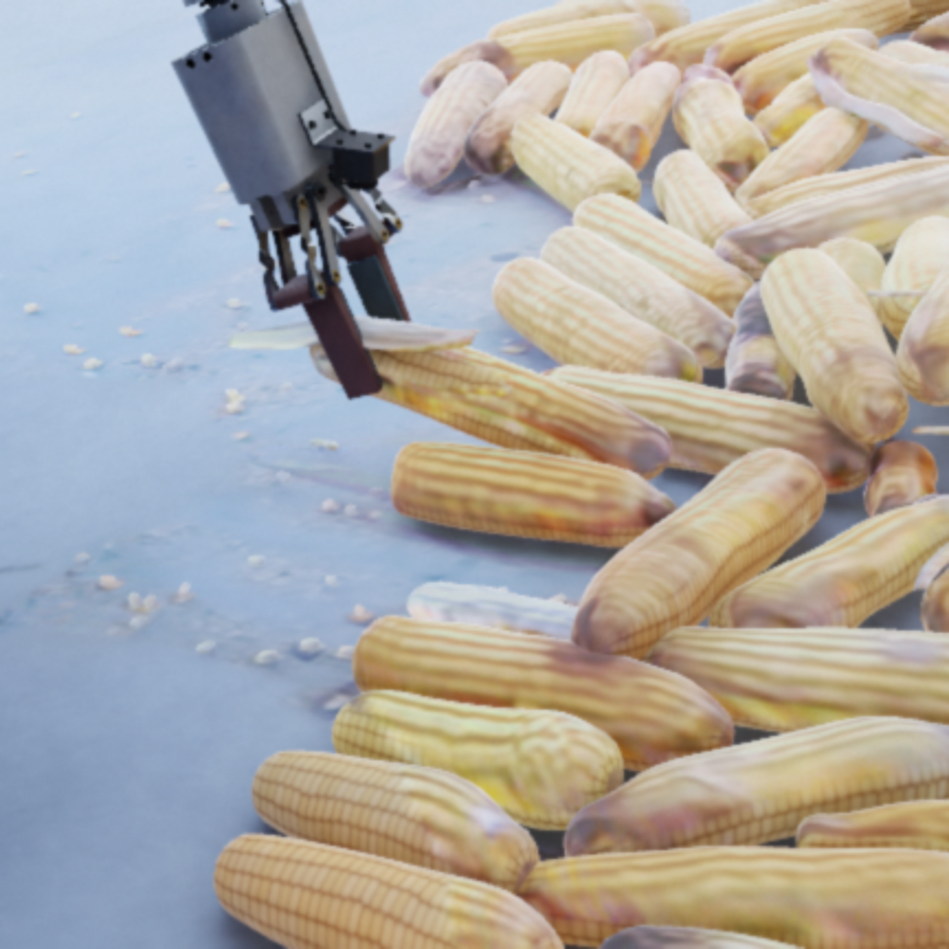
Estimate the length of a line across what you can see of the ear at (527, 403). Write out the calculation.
Real size ≈ 17.4 cm
Edge pixels: (362, 338), (669, 460)
Size in pixels = √((669 - 362)² + (460 - 338)²) = 330 px
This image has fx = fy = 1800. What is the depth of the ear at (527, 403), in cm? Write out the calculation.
Depth = focal length × real size / size in pixels = 1800 × 17.4 / 330 = 94.9 cm
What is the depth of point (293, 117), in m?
0.926
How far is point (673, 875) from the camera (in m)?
0.653
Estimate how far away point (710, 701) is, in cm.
74.0
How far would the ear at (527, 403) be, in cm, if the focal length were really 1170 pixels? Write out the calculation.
Depth = focal length × real size / size in pixels = 1170 × 17.4 / 330 = 61.7 cm
